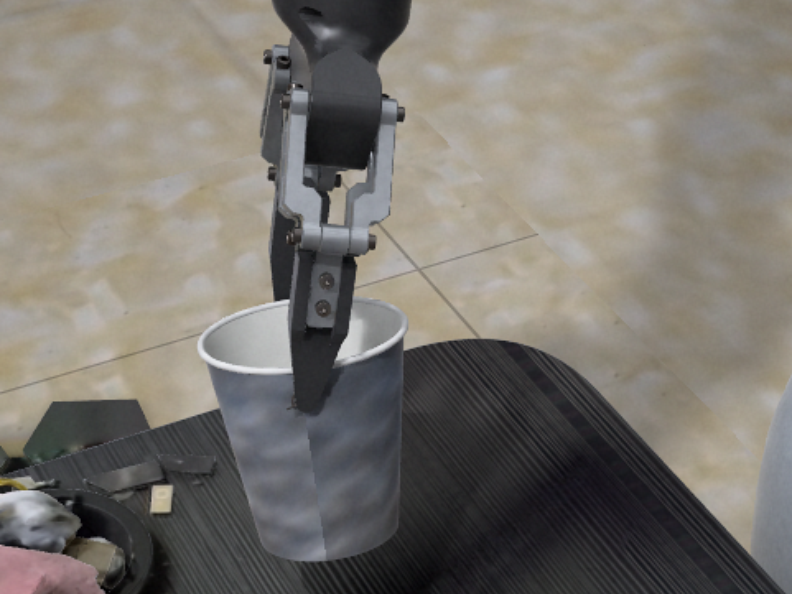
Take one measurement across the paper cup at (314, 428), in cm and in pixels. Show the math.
True size ≈ 6.5 cm
Opposite edges: (225, 428), (401, 428)
Size in pixels = 401 - 225 = 176 px
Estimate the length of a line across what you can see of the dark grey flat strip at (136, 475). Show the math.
True size ≈ 2.8 cm
Opposite edges: (97, 485), (161, 469)
Size in pixels = sqrt((161 - 97)^2 + (485 - 469)^2) = 66 px
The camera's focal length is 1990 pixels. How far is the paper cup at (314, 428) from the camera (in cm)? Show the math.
Distance from the camera = focal length * true size / size in pixels = 1990 * 6.5 / 176 = 73.5 cm
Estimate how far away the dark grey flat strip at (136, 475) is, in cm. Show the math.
Distance from the camera = focal length * true size / size in pixels = 1990 * 2.8 / 66 = 84.4 cm
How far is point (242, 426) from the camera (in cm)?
73.2
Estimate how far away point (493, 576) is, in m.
0.832
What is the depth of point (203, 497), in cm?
86.5
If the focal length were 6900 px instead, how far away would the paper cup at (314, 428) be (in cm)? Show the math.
Distance from the camera = focal length * true size / size in pixels = 6900 * 6.5 / 176 = 254.8 cm
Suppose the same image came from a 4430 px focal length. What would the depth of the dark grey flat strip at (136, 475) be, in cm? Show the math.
Distance from the camera = focal length * true size / size in pixels = 4430 * 2.8 / 66 = 187.9 cm
